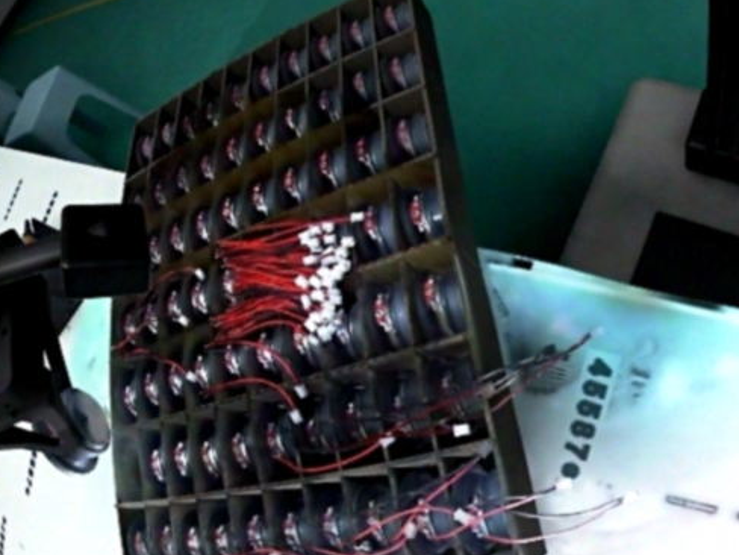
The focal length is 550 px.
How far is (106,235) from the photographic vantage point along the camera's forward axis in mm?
230

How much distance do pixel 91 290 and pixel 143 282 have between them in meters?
0.024

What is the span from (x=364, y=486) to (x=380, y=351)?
0.082 meters

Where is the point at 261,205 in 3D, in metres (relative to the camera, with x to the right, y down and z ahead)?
(-0.084, -0.053, 0.418)

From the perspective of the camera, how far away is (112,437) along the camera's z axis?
425 millimetres

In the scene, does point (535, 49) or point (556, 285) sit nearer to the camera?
point (556, 285)

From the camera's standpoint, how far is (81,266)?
215mm

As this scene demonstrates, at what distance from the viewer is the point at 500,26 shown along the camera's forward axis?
4.452 ft

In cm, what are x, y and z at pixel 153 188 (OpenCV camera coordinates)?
(-20.7, -7.9, 49.5)

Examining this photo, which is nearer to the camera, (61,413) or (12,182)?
(61,413)

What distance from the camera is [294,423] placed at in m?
0.336

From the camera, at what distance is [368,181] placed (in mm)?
360

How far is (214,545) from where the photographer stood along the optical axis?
340 mm

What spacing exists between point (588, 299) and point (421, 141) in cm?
15.1

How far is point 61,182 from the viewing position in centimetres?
74.2

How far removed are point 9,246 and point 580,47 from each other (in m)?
1.311

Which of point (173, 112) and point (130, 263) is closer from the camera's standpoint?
point (130, 263)
